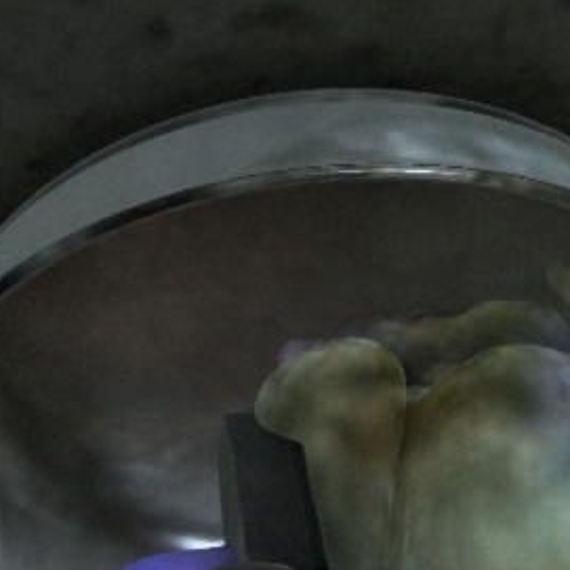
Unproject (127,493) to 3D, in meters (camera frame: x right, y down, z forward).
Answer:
(-0.029, 0.038, 0.290)

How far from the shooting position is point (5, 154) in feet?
0.743

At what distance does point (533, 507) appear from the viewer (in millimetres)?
145

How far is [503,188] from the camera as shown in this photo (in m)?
0.201

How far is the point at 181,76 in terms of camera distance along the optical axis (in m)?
0.219

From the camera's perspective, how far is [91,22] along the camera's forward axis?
21.0cm

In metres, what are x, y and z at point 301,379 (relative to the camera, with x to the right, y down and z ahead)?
(0.002, 0.010, 0.162)

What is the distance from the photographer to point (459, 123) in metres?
0.213

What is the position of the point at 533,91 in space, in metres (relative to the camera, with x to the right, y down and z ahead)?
(0.035, -0.027, 0.226)

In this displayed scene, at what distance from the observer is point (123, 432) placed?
0.276 metres

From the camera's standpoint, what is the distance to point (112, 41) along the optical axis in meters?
0.213

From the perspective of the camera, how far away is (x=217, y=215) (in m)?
0.238
